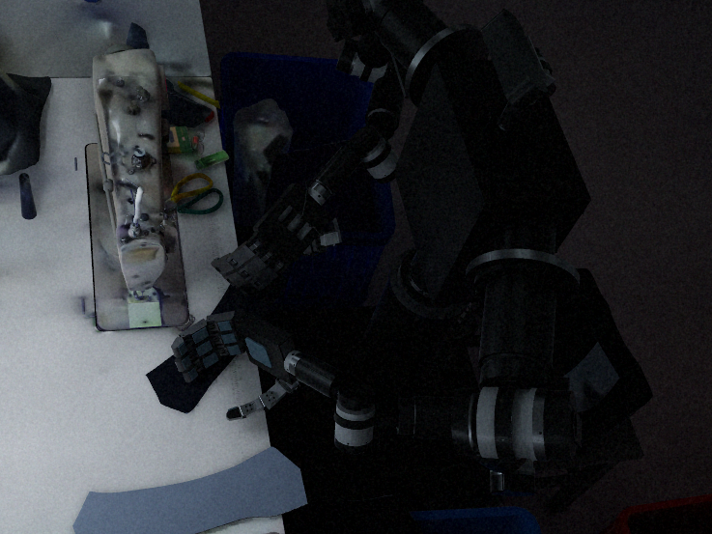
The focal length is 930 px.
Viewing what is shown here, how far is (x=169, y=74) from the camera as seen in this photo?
220.7 cm

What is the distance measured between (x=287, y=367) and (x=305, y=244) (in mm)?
266

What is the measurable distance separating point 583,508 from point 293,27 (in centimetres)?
200.4

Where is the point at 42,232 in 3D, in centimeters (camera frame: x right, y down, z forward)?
(-64.5, -7.2, 189.4)

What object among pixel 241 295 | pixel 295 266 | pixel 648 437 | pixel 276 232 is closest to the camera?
pixel 276 232

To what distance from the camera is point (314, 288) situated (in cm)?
243.3

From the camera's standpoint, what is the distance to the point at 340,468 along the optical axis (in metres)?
2.130

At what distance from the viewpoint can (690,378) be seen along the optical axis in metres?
2.961

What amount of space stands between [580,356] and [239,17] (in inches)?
77.86

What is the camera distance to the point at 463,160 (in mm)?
1390

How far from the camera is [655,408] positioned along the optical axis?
9.413 ft

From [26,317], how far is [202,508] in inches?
20.26

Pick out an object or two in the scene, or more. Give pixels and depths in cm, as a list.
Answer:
- sewing machine (151, 264): 171.3 cm
- grey fabric panel (231, 498): 165.8 cm

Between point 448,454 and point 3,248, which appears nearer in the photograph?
point 3,248

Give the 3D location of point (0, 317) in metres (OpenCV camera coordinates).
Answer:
(-0.686, 0.097, 1.770)

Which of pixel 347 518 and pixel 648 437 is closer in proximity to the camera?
pixel 347 518

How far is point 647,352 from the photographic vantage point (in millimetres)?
2982

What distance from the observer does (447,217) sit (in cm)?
146.0
